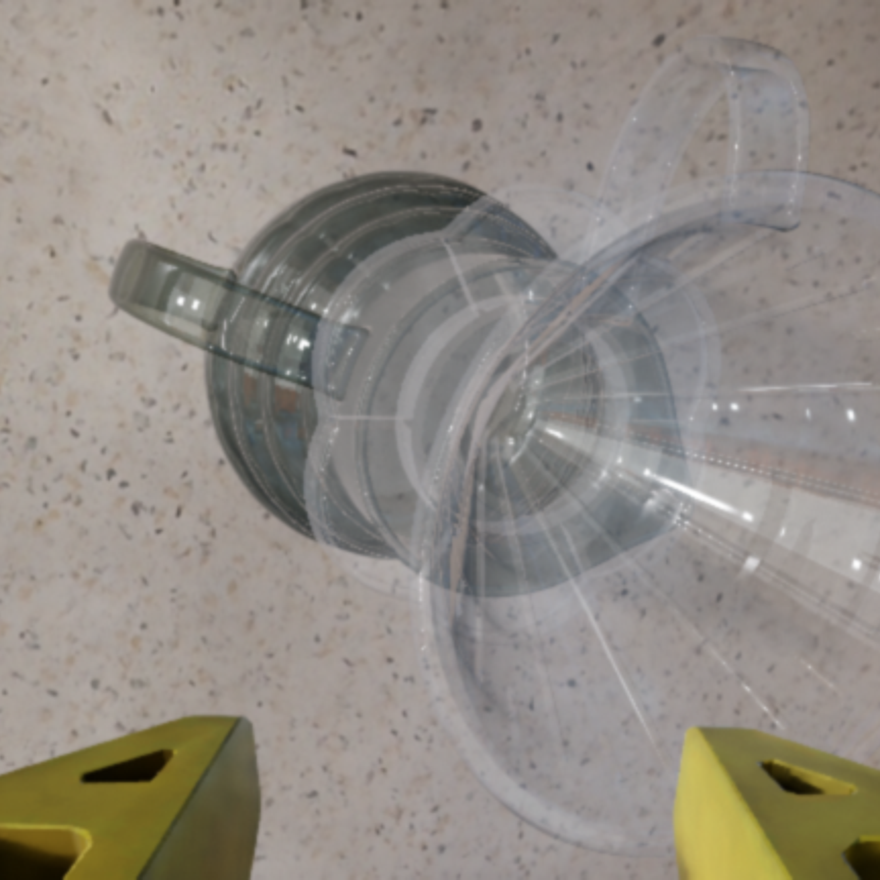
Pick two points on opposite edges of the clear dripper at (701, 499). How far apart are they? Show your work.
Real size ≈ 12.3 cm
Endpoints: (492, 191), (873, 753)
Size in the image = sqrt((873 - 492)^2 + (753 - 191)^2) = 679 px
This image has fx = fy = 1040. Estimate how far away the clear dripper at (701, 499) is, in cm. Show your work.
Depth = focal length * real size / size in the image = 1040 * 12.3 / 679 = 18.8 cm
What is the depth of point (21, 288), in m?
0.26
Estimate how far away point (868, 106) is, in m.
0.36
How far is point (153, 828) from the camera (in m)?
0.07
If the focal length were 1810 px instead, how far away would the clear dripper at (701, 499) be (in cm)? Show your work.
Depth = focal length * real size / size in the image = 1810 * 12.3 / 679 = 32.8 cm
